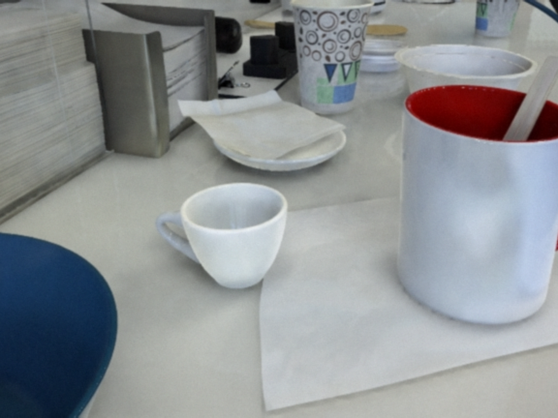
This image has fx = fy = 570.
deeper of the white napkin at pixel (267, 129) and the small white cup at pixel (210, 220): the white napkin
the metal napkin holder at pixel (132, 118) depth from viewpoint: 51.3 cm
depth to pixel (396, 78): 77.2 cm
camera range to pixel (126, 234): 40.4 cm
